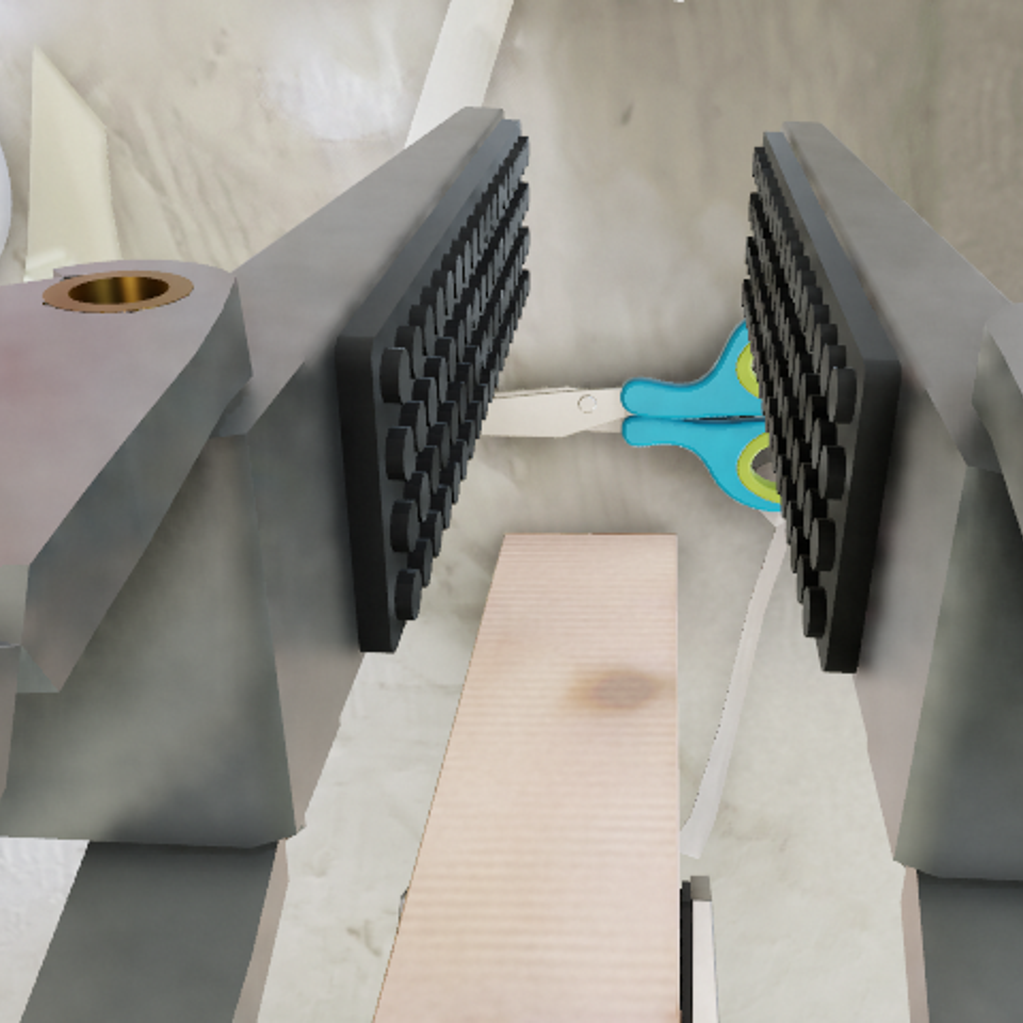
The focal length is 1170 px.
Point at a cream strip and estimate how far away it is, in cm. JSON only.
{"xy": [62, 135], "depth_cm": 31.6}
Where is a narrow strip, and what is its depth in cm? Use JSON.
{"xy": [695, 834], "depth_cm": 42.3}
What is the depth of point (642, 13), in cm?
30.1
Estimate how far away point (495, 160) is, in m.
0.107
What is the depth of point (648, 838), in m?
0.247
